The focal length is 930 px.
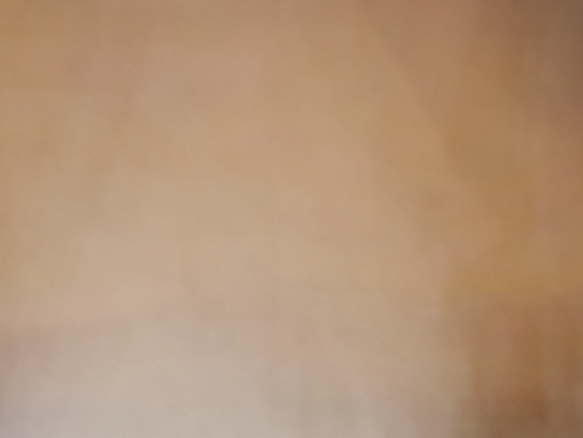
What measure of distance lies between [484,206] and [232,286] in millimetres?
11

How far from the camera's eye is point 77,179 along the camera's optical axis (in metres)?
0.03

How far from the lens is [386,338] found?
43 mm

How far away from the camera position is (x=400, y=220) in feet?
0.12

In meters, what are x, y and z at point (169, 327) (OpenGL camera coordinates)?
(-0.006, -0.005, -0.043)

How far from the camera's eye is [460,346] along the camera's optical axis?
0.144 feet

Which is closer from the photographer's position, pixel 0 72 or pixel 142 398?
pixel 0 72

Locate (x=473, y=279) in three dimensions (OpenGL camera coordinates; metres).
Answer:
(0.007, -0.002, -0.039)

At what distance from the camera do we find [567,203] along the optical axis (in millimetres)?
35

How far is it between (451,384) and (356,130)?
0.02m

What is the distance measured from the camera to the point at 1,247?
1.46 inches

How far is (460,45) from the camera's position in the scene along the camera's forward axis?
0.092ft

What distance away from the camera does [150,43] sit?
0.091 ft

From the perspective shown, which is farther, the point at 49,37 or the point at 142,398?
the point at 142,398

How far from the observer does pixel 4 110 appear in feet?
0.10

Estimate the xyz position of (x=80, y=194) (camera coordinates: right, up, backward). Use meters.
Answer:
(-0.008, 0.001, -0.034)

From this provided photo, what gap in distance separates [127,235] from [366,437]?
2.3 cm

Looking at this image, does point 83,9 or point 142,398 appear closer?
point 83,9
